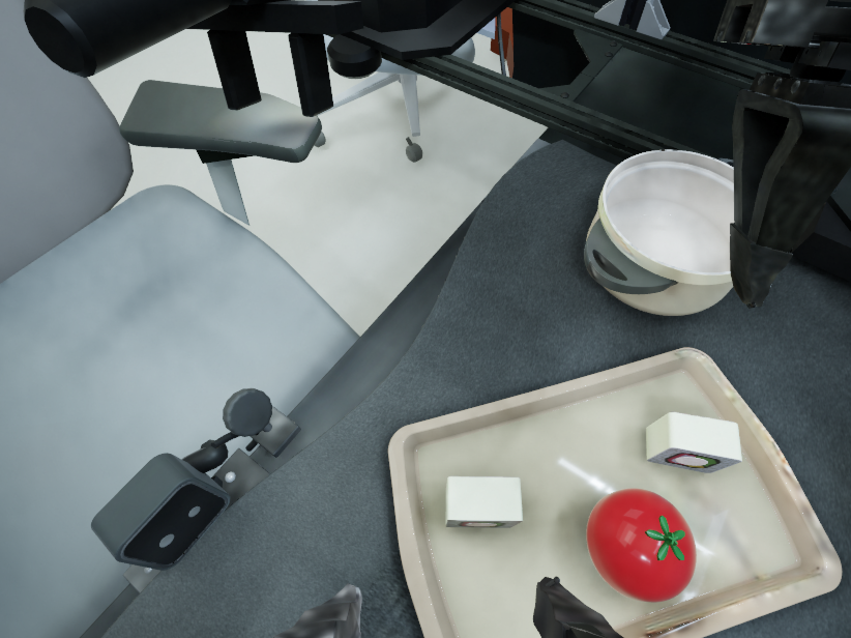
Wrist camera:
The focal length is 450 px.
wrist-cam fingertip alignment to the toy pot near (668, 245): 0.173 m right and 0.131 m up
tool-frame up/down offset to the white block near (663, 445): 0.012 m up
distance from camera to the white rectangular block near (480, 502): 0.226 m
tool tip to the toy tomato: 0.114 m
fingertip move to the spot at (407, 337): 0.026 m left, 0.064 m up and 0.178 m forward
